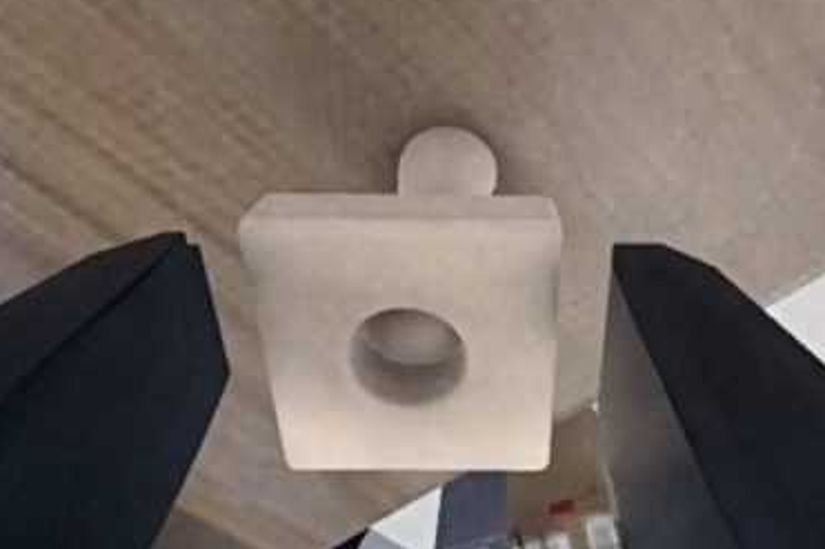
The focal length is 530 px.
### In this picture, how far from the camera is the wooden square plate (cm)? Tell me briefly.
Somewhere near 7.1 centimetres.

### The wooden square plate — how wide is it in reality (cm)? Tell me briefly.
4.2 centimetres or so.

